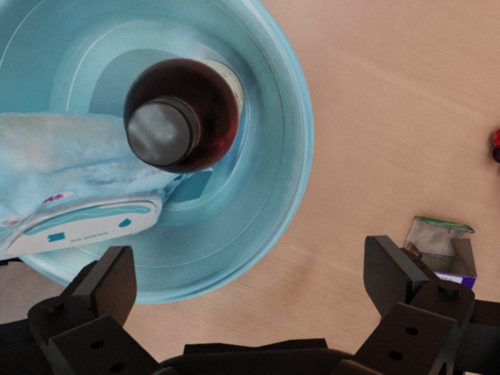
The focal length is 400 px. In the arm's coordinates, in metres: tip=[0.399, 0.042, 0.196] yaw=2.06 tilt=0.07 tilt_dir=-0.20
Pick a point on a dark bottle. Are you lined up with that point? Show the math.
Dark bottle: at (215, 114)
Going straight down, the gripper lands at: (254, 141)
Error right in the picture ≈ -0.017 m
Error up in the picture ≈ 0.047 m
Picture right, in the arm's axes = (cos(yaw), sin(yaw)) = (cos(2.06), sin(2.06)) = (-0.470, 0.883)
Picture up, in the arm's axes = (-sin(yaw), cos(yaw)) = (-0.883, -0.470)
Move = error right * picture right + error up * picture up = -0.017 * (-0.470, 0.883) + 0.047 * (-0.883, -0.470) = (-0.034, -0.037) m
New position = tip + move = (0.399, 0.042) + (-0.034, -0.037) = (0.365, 0.005) m
Length of the move = sqrt((-0.034)^2 + (-0.037)^2) = 0.050 m
Lined up (within 0.02 m)? 0.050 >= 0.02, so no
